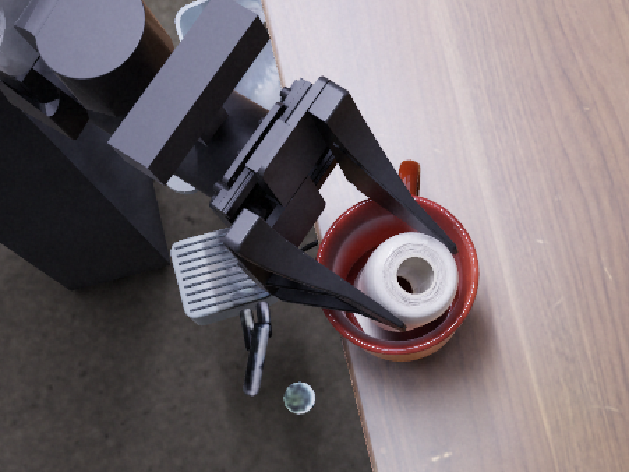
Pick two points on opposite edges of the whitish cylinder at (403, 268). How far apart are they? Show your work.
Physical size: about 5.0 cm
Edges: (378, 247), (448, 307)
Apparent size = sqrt((448 - 378)^2 + (307 - 247)^2) = 92 px
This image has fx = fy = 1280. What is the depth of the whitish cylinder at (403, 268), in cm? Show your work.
Depth = focal length * physical size / apparent size = 1280 * 5.0 / 92 = 69.6 cm
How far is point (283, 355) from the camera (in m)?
1.69
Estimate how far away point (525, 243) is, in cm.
81.1
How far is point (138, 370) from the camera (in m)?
1.70
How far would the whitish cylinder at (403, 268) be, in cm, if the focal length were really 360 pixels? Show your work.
Depth = focal length * physical size / apparent size = 360 * 5.0 / 92 = 19.6 cm
